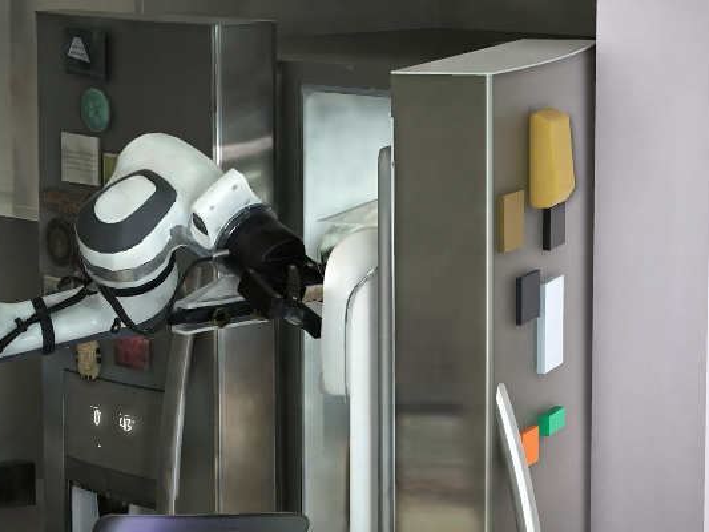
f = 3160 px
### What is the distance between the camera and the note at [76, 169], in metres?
4.02m.

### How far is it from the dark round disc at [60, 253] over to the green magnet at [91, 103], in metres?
I'd say 0.22m.

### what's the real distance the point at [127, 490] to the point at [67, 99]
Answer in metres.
That's roughly 0.50m.

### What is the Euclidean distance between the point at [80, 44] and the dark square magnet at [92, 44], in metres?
~0.03m

